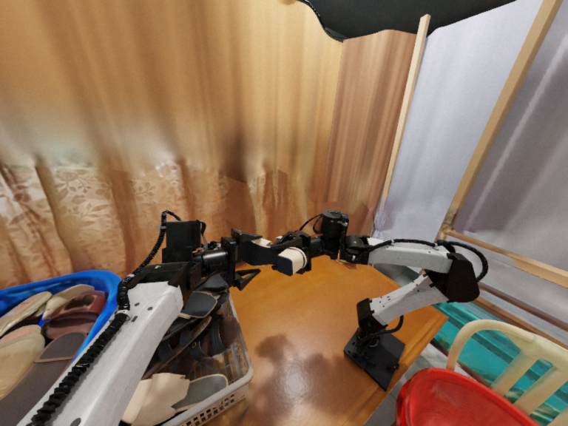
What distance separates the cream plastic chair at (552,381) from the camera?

Looks like 511 mm.

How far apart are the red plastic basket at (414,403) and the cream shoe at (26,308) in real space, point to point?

I get 1263 mm.

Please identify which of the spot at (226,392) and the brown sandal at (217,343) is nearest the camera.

The spot at (226,392) is nearer.

